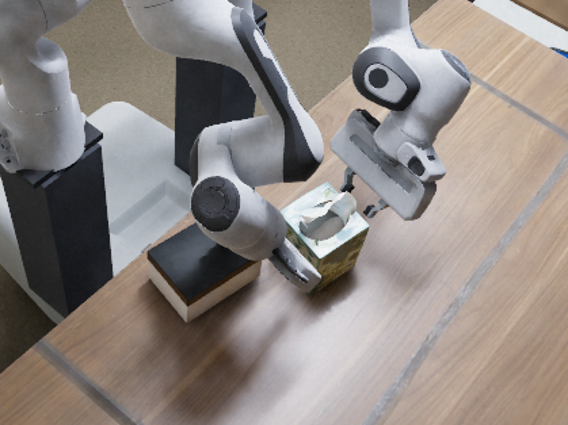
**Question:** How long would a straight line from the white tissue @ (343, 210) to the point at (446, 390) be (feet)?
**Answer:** approx. 1.1 feet

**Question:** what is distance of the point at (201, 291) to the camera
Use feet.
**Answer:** approx. 4.2 feet

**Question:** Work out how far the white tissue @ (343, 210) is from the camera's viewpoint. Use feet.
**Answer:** approx. 4.5 feet

